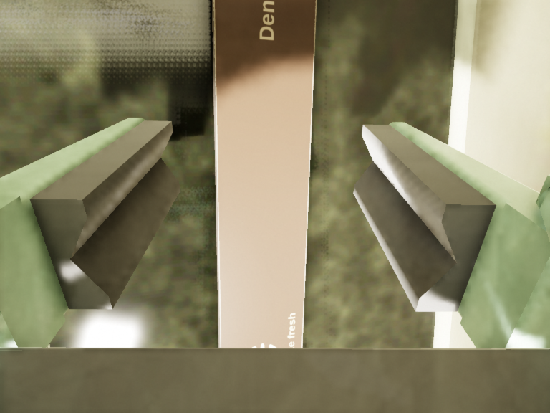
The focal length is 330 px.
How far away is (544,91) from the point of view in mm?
106

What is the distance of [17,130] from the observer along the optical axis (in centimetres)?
10.9

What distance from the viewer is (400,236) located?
7.0cm

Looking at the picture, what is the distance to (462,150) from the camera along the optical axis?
14.1 centimetres

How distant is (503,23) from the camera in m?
0.118

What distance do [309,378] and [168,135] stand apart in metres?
0.079

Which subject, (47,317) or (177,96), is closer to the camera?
(47,317)

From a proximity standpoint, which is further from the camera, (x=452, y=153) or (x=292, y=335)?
(x=292, y=335)

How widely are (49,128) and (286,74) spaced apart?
0.081 m

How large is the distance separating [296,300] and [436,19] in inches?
4.81

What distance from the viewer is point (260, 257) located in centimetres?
11.5

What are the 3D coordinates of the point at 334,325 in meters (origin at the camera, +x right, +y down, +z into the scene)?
(0.027, 0.055, 0.152)

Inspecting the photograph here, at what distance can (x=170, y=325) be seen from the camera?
0.135 m

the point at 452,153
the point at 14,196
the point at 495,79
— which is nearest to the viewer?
the point at 14,196

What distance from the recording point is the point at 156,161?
0.092m

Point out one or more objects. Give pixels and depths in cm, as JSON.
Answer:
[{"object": "dark brown box", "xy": [260, 278], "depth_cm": 11.7}]

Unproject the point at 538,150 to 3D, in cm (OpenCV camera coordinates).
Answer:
(8.8, -1.9, 11.0)

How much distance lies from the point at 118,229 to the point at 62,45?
79mm
